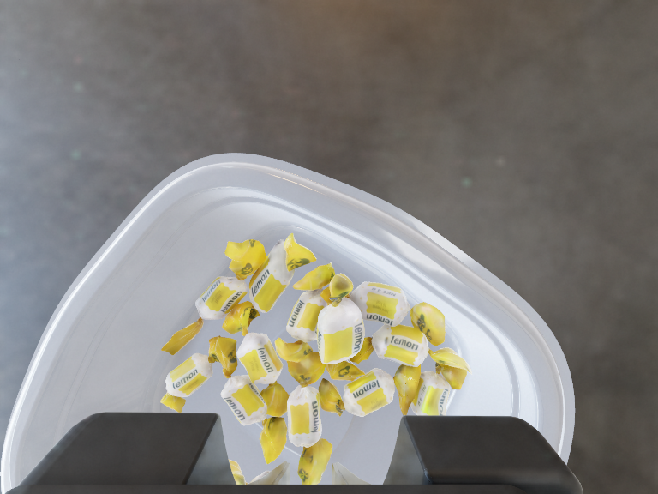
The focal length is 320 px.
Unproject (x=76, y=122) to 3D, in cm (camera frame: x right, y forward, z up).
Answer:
(-14.1, 17.9, 7.0)

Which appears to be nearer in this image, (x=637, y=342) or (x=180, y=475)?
(x=180, y=475)

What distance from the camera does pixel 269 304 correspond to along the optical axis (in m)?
0.155

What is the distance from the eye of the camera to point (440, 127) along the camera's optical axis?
160mm

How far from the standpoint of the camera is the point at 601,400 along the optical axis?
0.485 feet

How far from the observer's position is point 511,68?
0.158 metres

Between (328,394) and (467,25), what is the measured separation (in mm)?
195

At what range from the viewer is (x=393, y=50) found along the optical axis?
6.47 inches

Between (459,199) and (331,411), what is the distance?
0.119 metres

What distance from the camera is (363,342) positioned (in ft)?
0.494

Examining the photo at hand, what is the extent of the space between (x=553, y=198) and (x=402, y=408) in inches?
4.80

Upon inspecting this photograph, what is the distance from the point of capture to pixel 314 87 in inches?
6.59

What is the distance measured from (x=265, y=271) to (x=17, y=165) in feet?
0.520

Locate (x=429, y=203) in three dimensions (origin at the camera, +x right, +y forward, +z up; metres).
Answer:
(0.050, 0.159, 0.022)

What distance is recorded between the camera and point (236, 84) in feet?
0.562

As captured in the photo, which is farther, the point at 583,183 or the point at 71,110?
the point at 71,110

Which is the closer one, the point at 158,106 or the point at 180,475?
the point at 180,475

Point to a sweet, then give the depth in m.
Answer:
(315,465), 0.147 m
